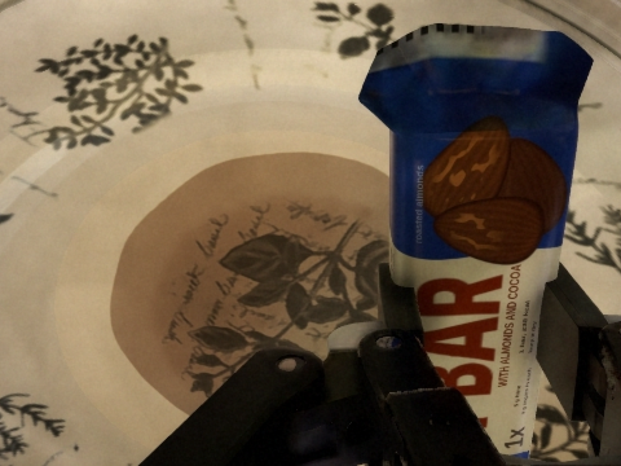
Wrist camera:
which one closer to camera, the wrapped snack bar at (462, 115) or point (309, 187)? The wrapped snack bar at (462, 115) sits closer.
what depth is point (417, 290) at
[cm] Around 15.2cm.
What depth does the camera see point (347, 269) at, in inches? About 10.4in from the camera.
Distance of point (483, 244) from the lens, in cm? 14.5cm or so.
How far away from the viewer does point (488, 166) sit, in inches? About 5.3in.
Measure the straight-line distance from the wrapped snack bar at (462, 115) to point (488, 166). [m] Approximately 0.011m.
